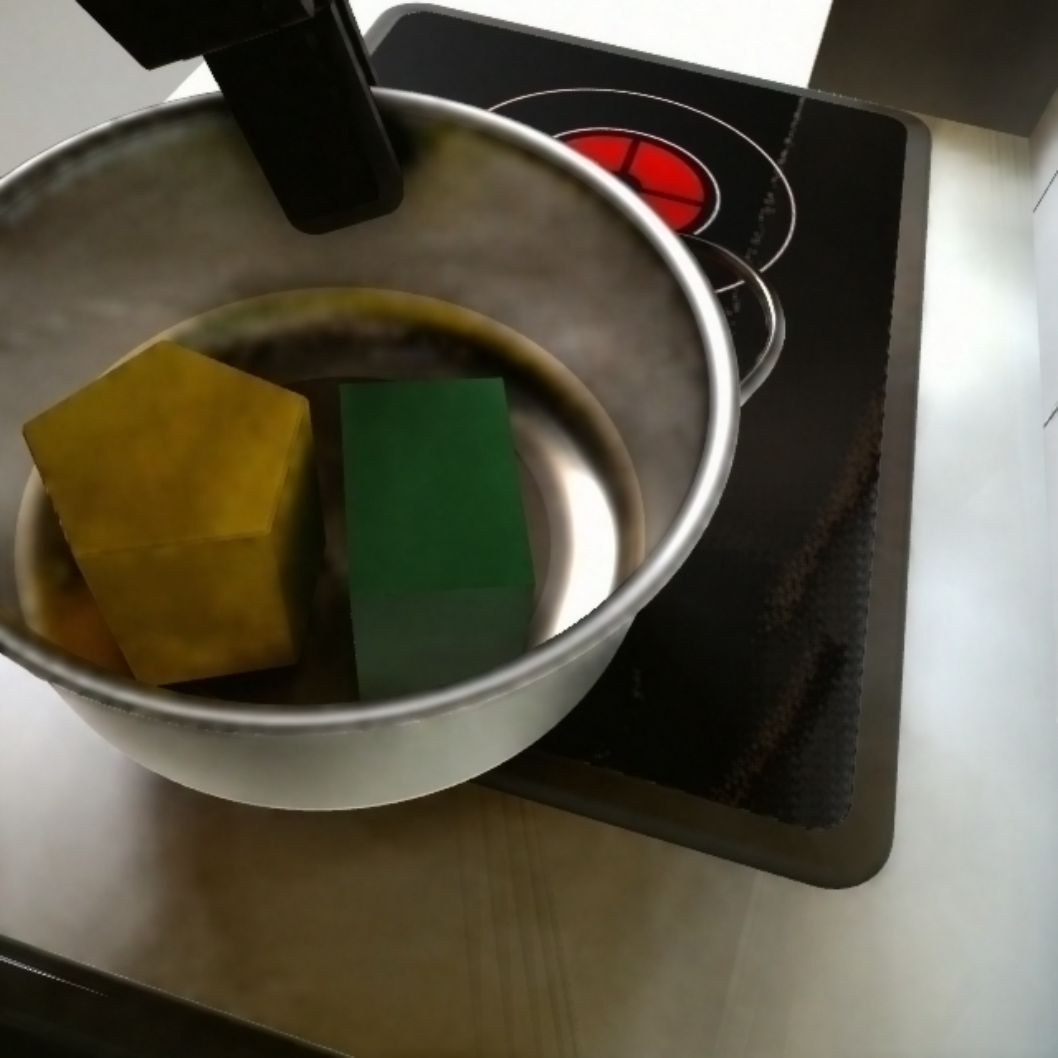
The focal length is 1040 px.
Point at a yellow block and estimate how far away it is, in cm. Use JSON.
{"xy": [230, 548], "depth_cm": 14.3}
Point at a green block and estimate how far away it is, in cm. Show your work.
Pixel: (443, 495)
Edge pixels: (347, 542), (527, 533)
Apparent size = √((527 - 347)² + (542 - 533)²) = 180 px
Real size ≈ 2.6 cm
Depth = focal length × real size / apparent size = 1040 × 2.6 / 180 = 15.0 cm
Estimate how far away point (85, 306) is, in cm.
18.6
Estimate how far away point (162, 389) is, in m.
0.154
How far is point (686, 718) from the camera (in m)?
0.205
